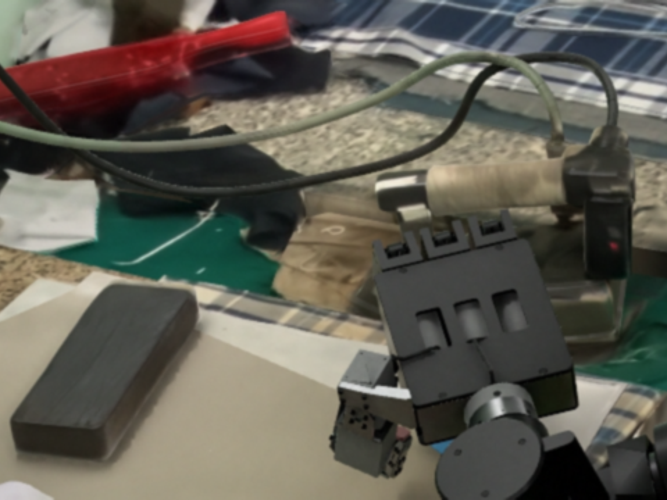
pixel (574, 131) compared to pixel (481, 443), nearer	Pixel (481, 443).
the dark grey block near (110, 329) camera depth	2.57 m.
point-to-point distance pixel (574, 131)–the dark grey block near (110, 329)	0.46 m.
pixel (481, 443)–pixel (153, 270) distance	0.73 m.
